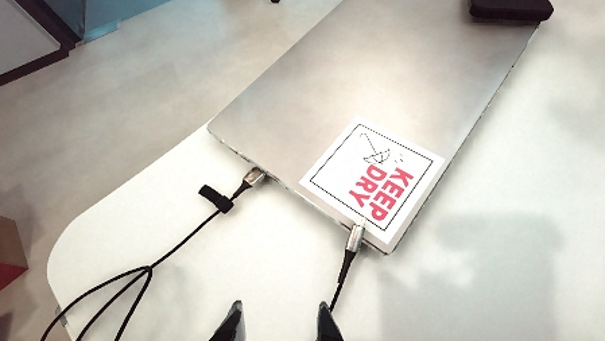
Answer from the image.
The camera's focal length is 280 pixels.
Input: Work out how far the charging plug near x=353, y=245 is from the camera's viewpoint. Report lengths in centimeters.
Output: 21.2 centimeters
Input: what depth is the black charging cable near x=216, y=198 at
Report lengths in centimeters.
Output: 28.0 centimeters
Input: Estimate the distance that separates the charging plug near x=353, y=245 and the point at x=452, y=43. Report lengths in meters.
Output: 0.247 meters
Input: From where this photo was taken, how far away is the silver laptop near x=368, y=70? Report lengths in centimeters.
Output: 30.4 centimeters
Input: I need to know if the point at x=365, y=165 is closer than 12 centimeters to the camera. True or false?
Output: false
